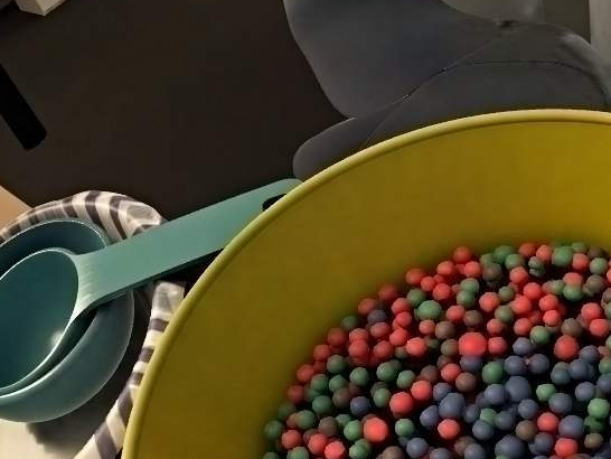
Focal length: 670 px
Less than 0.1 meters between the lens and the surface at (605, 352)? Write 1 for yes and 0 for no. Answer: 0
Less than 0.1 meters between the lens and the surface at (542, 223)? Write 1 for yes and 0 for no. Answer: 0
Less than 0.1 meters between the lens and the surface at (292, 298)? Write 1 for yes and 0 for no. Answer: 0
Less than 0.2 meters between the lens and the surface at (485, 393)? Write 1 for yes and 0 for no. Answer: 1
